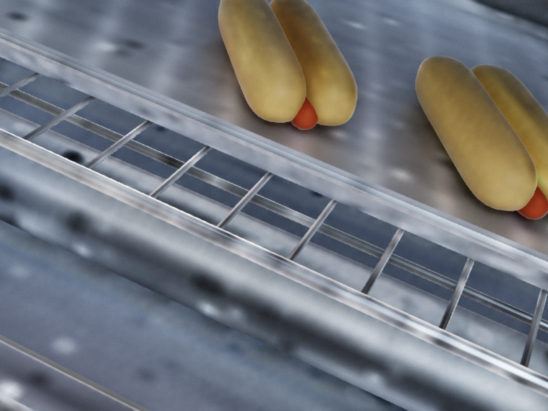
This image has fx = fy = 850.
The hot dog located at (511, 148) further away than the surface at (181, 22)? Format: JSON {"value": false}
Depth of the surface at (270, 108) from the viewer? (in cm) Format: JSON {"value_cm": 23.7}
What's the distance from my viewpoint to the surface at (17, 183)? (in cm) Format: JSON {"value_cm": 27.3}
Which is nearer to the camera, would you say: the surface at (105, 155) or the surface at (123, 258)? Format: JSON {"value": "surface at (105, 155)"}
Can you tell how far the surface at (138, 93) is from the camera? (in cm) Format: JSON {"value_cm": 21.9}
